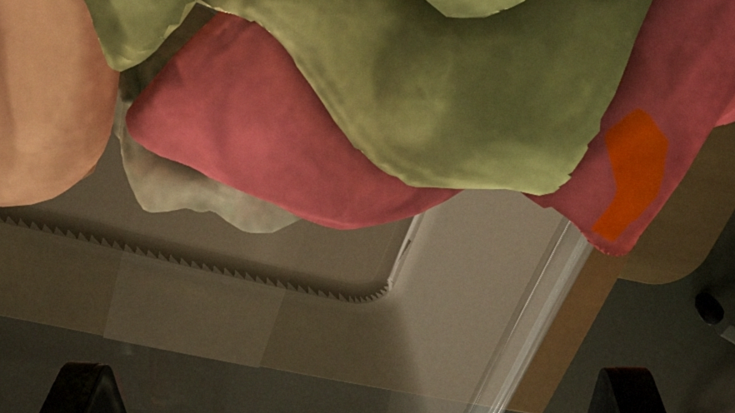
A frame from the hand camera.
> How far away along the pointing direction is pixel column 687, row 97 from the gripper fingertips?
51 mm
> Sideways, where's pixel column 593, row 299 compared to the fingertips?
right 105 mm
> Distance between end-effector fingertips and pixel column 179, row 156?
105 mm
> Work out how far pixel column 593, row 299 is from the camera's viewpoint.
338 mm
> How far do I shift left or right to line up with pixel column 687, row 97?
right 76 mm
